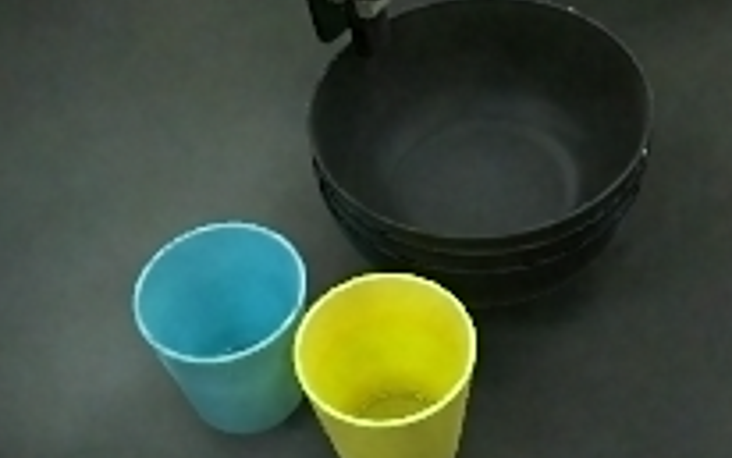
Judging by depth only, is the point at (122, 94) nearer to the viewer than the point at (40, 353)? no
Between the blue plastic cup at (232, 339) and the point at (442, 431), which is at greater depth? blue plastic cup at (232, 339)
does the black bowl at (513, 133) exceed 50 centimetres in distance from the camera yes
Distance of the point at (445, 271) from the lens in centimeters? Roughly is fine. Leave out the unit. 53
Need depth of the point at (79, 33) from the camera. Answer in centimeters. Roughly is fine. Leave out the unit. 78
